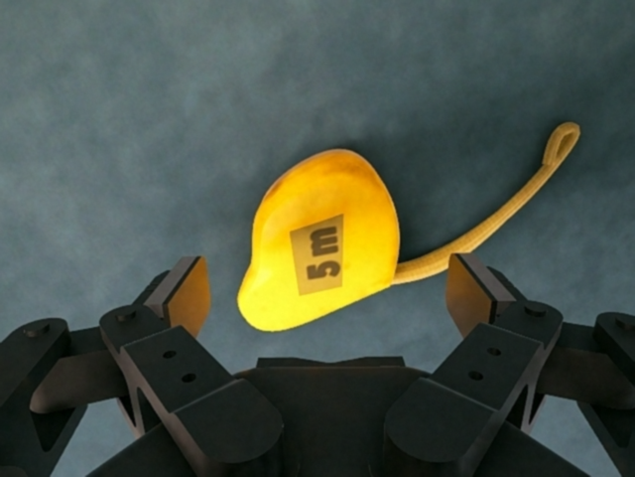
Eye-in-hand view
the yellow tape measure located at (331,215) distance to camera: 7.2 inches
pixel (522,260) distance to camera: 9.0 inches
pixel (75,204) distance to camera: 8.6 inches
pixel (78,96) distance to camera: 7.8 inches
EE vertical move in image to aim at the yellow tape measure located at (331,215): up
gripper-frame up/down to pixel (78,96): up by 2.4 inches
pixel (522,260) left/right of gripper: right
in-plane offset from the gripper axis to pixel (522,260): right by 4.3 inches; down by 1.0 inches
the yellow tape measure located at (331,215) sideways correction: right by 0.1 inches
